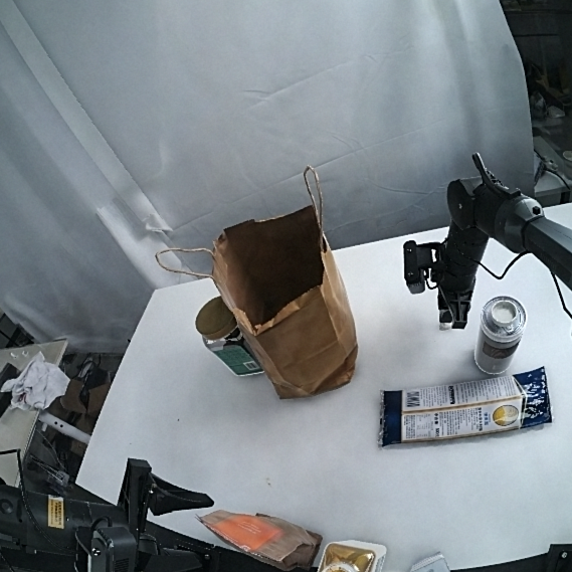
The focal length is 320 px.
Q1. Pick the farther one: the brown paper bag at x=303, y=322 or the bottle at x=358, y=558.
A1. The brown paper bag.

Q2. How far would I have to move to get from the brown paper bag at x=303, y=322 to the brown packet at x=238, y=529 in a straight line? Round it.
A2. 0.28 m.

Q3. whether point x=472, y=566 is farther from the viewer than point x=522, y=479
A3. Nope.

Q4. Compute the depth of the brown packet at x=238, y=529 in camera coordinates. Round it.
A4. 0.31 m.

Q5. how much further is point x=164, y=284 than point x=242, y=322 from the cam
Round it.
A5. 0.77 m.

